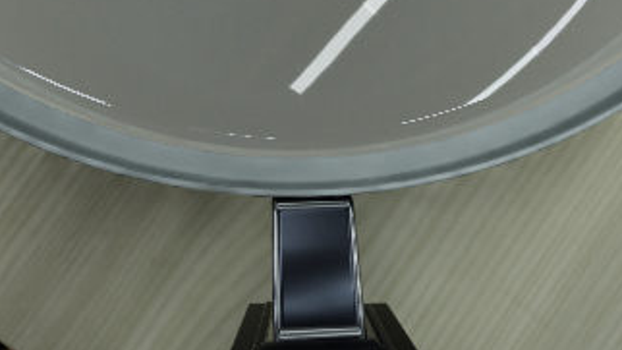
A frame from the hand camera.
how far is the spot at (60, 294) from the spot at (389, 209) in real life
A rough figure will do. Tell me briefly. About 13 centimetres, straight-line.
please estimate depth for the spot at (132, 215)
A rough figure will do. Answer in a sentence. The camera is 15 centimetres from the spot at (132, 215).
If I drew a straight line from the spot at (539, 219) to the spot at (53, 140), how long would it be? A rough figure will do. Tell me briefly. Just about 17 centimetres.
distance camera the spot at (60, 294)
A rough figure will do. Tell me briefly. Roughly 15 centimetres from the viewpoint.
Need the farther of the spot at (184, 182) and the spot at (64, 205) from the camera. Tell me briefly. The spot at (64, 205), I'd say.
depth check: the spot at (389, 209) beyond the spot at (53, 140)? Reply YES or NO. YES
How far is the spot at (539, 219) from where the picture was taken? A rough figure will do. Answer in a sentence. It's about 16 centimetres away.
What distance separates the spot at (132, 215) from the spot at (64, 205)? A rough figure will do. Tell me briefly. Approximately 3 centimetres.
